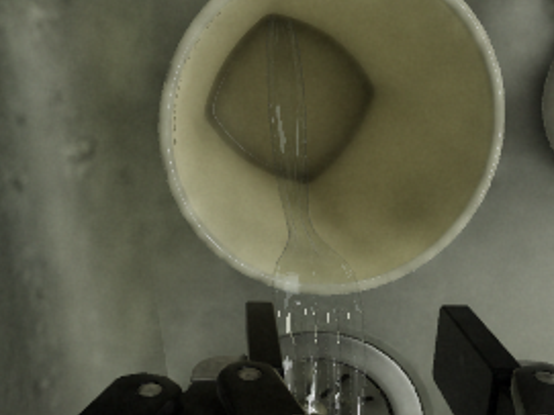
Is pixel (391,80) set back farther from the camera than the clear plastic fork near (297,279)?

Yes.

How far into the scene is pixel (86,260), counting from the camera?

Approximately 0.277 metres.

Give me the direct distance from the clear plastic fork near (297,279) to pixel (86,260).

Approximately 0.137 metres.

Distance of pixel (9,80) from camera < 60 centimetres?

Yes.

